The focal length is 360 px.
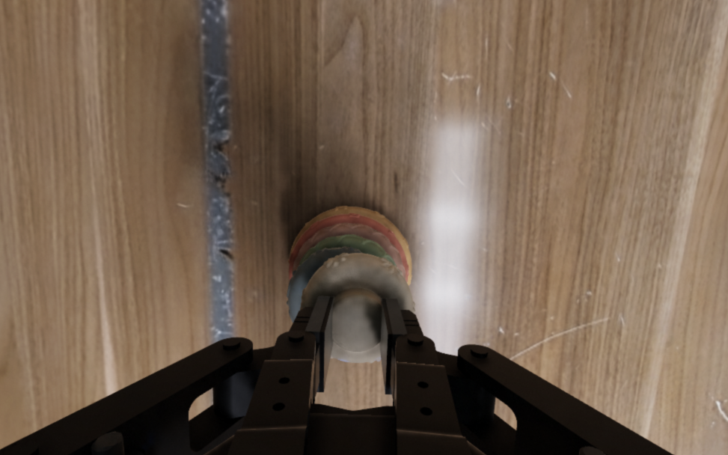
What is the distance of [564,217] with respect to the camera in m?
0.272

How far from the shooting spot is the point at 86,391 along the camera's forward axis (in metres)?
0.302

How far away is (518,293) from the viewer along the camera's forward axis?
28.2 cm

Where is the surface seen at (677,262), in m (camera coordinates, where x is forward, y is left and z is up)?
(0.276, -0.242, -0.027)

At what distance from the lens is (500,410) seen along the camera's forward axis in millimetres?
298

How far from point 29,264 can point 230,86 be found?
220 millimetres

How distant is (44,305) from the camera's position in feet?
0.953

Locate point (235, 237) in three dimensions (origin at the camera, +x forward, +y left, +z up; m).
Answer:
(0.279, 0.101, -0.008)

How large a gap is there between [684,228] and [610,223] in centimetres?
5.5

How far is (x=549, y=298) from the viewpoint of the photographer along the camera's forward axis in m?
0.282

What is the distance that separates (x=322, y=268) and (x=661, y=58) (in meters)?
0.283

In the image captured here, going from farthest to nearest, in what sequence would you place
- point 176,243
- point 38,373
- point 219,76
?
point 38,373, point 176,243, point 219,76

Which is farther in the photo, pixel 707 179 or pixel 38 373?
pixel 38 373

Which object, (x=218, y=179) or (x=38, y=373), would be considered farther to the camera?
(x=38, y=373)

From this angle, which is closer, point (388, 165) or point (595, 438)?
point (595, 438)

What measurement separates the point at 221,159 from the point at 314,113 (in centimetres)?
7.9

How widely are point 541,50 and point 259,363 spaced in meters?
0.272

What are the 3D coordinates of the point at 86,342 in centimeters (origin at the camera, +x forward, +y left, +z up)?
(29.5, 23.2, -9.6)

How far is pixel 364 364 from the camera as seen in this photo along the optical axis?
29.4 centimetres

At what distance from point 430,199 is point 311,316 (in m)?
0.167

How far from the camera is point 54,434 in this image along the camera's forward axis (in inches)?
2.71

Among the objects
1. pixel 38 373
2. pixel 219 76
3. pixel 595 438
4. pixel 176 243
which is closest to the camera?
pixel 595 438

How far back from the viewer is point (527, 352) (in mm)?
290
